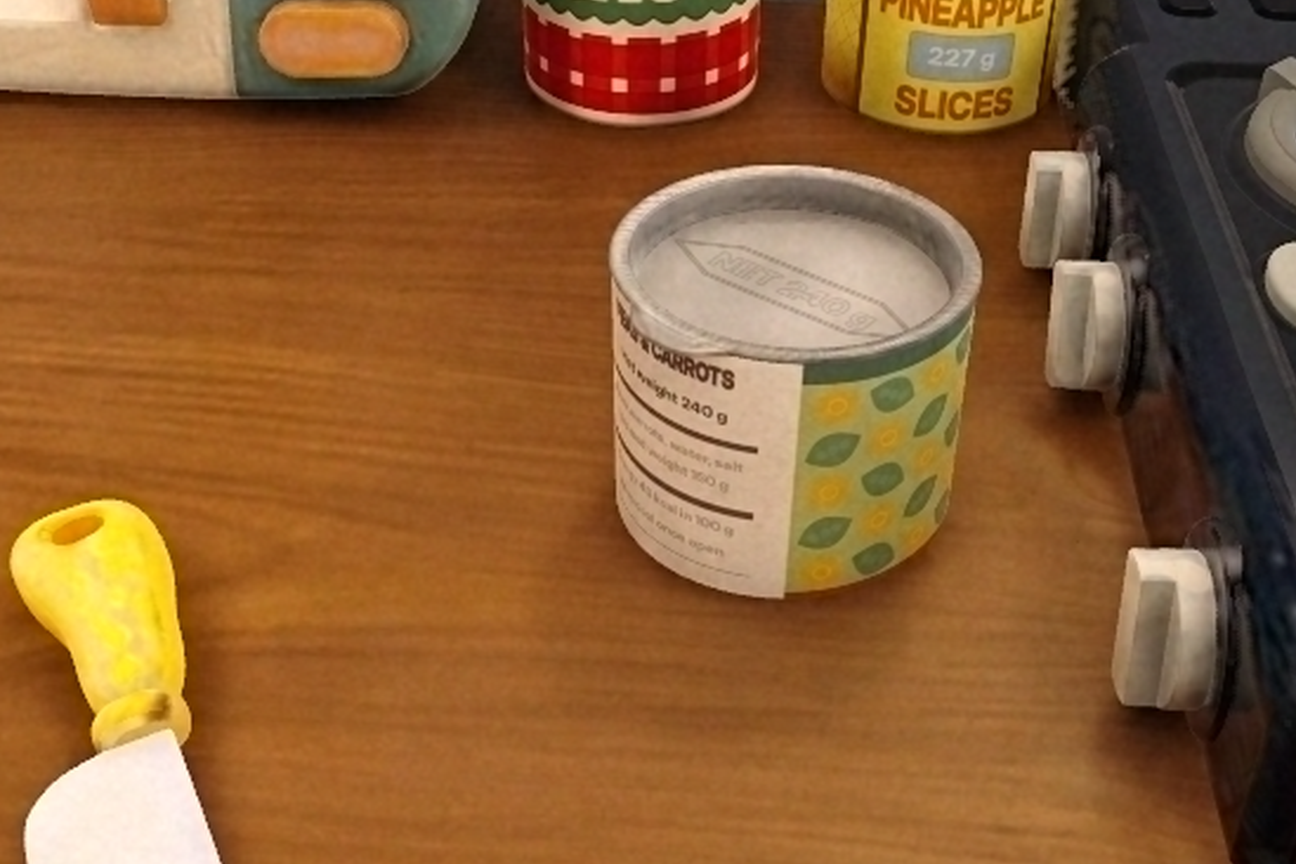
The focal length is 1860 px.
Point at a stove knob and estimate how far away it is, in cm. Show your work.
Location: (1150, 617)
Edge pixels: (1158, 707), (1176, 550)
Size in the image = √((1176 - 1158)² + (707 - 550)²) = 158 px
Actual size ≈ 2.7 cm
Depth = focal length × actual size / size in the image = 1860 × 2.7 / 158 = 31.8 cm
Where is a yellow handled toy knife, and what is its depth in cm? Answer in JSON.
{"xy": [138, 848], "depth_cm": 28.5}
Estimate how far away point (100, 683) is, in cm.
30.5
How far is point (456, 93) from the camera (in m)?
0.508
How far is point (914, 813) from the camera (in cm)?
30.3
